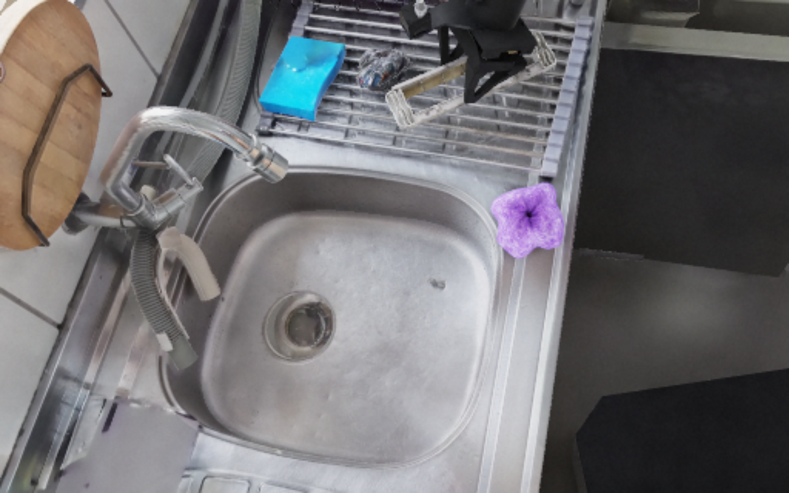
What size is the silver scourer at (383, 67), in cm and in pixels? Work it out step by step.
Physical size ~ 5.4 cm
Opposite edges: (383, 48), (383, 92)
Apparent size = 92 - 48 = 44 px
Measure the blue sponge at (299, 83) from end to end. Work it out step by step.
Physical size ~ 10.8 cm
Opposite edges: (284, 113), (321, 40)
Apparent size = sqrt((321 - 284)**2 + (113 - 40)**2) = 82 px
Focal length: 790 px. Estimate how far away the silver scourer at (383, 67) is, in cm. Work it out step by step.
Depth = focal length * physical size / apparent size = 790 * 5.4 / 44 = 97.0 cm
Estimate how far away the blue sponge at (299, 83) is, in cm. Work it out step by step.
Depth = focal length * physical size / apparent size = 790 * 10.8 / 82 = 104.0 cm
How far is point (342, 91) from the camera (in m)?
1.001
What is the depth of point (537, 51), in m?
0.905
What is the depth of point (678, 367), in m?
1.672
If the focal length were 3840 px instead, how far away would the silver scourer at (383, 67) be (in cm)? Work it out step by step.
Depth = focal length * physical size / apparent size = 3840 * 5.4 / 44 = 471.3 cm
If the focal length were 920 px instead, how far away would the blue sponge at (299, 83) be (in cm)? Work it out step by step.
Depth = focal length * physical size / apparent size = 920 * 10.8 / 82 = 121.2 cm
